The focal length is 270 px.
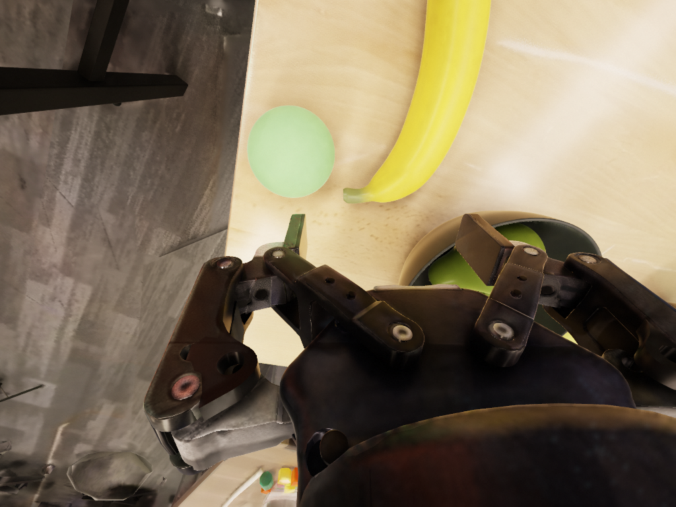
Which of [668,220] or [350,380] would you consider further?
[668,220]

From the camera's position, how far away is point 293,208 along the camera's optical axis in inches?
9.51

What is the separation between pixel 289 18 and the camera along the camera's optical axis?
17.4cm

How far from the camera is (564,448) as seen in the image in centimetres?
2.9

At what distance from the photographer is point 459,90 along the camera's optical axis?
16.7cm

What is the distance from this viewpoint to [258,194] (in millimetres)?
233

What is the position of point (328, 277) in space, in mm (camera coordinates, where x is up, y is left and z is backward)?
(-8, 3, -84)

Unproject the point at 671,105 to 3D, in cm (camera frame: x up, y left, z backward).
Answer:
(11.8, -26.6, -21.5)

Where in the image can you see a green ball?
(274, 159)

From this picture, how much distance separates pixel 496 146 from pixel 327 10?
0.530 ft

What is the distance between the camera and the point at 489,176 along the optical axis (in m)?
0.237

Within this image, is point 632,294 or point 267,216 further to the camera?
point 267,216

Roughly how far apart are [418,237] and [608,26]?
0.639ft

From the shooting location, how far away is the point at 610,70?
0.656 feet

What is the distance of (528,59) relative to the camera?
194 millimetres

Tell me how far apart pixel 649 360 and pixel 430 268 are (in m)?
0.198

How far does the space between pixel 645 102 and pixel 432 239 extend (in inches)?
7.80

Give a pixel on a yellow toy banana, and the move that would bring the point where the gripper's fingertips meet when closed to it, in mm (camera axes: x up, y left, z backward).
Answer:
(425, 143), offset (55, -35, -21)

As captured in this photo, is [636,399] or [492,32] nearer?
[636,399]
